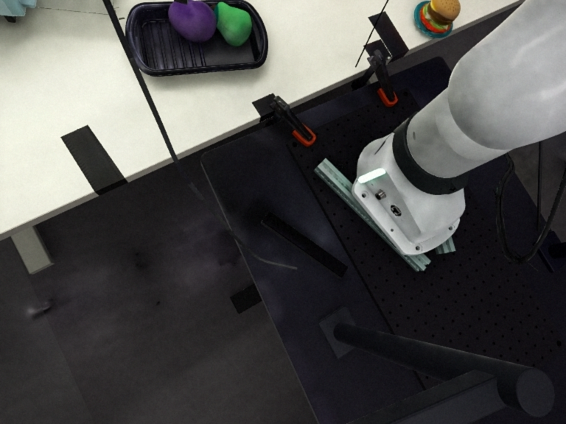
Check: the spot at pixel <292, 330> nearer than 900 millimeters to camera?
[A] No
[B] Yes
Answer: B
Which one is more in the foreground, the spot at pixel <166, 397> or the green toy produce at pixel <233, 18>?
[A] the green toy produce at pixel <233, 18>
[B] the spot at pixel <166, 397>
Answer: A
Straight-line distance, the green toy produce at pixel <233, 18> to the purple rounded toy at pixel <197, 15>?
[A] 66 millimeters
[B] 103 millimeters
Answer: A
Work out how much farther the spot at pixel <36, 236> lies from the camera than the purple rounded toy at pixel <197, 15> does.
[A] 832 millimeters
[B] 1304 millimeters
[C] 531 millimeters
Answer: C
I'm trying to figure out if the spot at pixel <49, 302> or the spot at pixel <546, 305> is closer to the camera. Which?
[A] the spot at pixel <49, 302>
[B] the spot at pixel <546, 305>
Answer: B
